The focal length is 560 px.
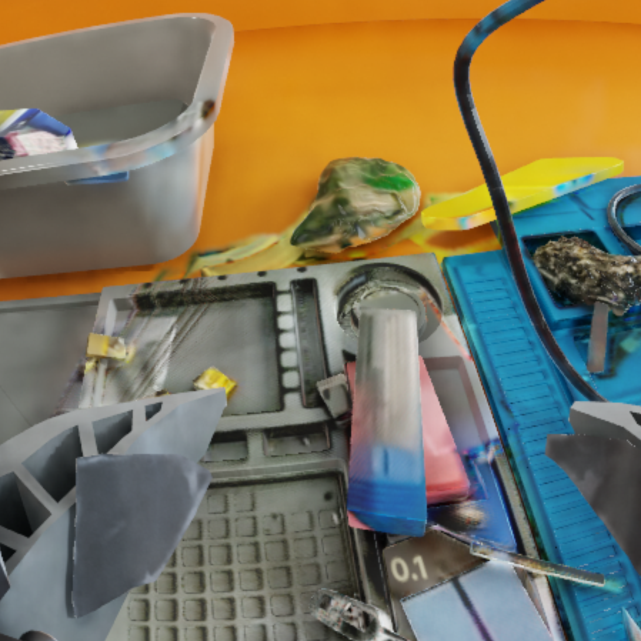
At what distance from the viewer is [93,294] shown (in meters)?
0.212

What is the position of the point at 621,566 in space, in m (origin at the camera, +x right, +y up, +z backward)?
(0.082, -0.073, -0.134)

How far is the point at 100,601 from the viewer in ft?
0.241

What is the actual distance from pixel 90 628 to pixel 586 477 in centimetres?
9.3

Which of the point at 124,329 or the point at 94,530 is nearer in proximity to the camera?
the point at 94,530

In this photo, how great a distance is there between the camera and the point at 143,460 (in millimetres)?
87

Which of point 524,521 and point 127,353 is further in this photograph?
point 127,353

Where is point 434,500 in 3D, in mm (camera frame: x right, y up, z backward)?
(31, -51, -151)

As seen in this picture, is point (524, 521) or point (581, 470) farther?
point (524, 521)

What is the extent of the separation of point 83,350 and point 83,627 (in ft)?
0.465

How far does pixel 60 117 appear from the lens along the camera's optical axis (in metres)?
0.263

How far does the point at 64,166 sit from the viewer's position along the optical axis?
0.166 metres

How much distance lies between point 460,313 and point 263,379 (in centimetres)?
7.5

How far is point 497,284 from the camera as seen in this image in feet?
0.684

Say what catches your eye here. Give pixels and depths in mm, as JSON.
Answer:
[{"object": "small elongated container", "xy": [397, 494], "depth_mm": 135}]

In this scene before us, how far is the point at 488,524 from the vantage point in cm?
14.3

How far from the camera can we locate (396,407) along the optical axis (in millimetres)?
153

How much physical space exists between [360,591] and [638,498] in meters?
0.082
